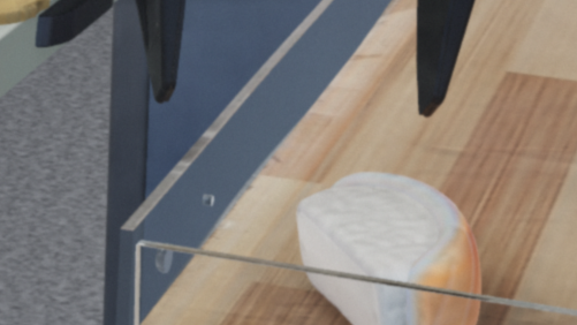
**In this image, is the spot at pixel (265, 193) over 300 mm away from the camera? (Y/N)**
Y.

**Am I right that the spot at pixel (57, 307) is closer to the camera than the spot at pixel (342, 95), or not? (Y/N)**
N.

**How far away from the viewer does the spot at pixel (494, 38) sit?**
727 mm.

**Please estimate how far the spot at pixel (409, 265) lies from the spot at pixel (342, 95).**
183 mm.

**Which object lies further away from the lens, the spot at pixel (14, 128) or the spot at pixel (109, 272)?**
The spot at pixel (14, 128).

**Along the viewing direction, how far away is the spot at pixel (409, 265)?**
488 mm.

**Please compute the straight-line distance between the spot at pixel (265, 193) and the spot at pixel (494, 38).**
165 mm.

